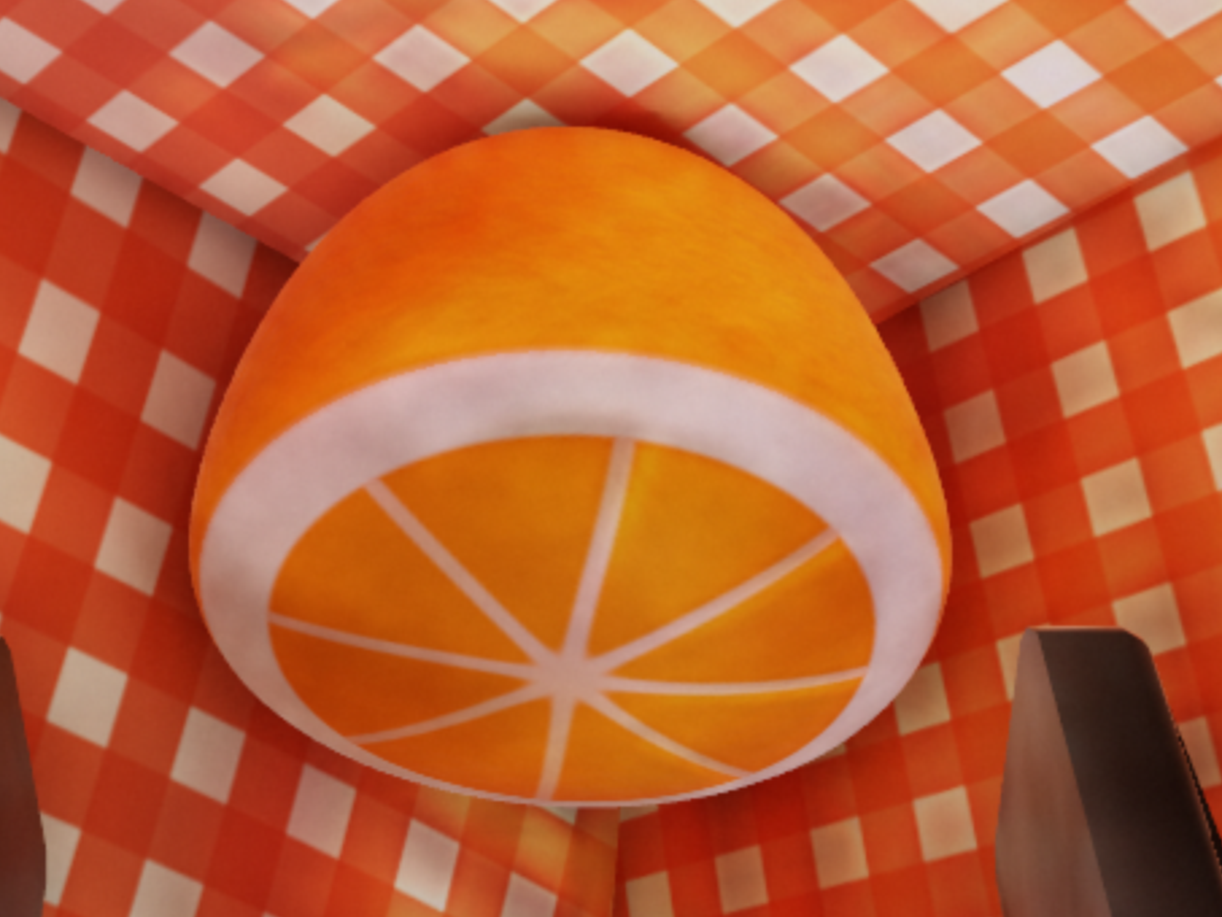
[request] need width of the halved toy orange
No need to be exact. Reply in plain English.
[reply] To grasp the halved toy orange, the gripper must open about 5 cm.
